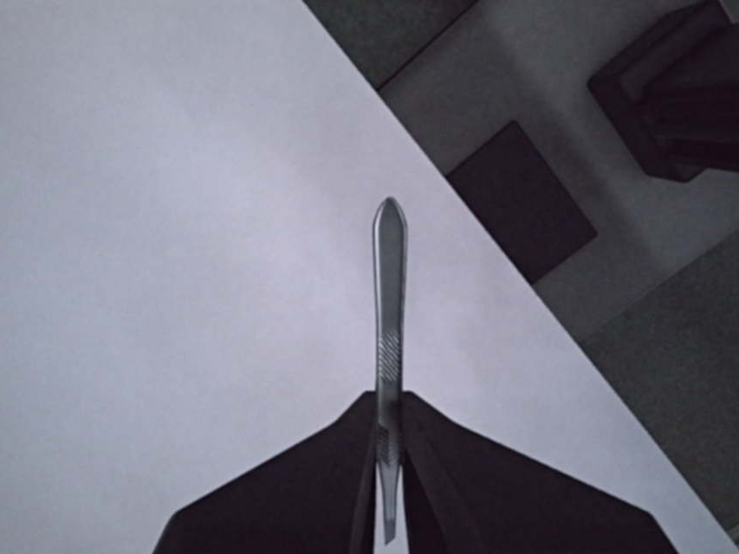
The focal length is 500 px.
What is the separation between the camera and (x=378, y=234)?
0.11 meters

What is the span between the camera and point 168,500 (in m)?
0.21

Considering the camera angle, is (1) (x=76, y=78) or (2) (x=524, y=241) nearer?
(1) (x=76, y=78)

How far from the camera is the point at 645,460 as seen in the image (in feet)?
0.69

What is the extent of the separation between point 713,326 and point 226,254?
3.424 feet

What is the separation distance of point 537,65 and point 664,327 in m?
0.60

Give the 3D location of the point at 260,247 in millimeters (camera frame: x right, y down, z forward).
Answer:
(-39, -11, 179)

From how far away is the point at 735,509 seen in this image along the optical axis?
107.5cm

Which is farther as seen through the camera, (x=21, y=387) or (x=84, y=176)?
(x=21, y=387)

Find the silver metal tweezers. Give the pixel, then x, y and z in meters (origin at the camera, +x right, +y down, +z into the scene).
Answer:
(388, 258), at (0.004, -0.004, 0.110)

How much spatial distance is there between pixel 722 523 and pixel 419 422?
1.36 metres

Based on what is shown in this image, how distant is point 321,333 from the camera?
0.621 feet

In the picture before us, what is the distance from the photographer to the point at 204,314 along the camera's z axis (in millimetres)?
186

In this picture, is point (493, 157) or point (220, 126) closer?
point (220, 126)

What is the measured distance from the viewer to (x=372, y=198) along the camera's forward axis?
0.17m

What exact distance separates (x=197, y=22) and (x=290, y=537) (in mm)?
158

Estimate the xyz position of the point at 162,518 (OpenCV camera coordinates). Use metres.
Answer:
(-0.090, 0.105, 0.215)

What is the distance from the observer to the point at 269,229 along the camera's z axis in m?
0.18
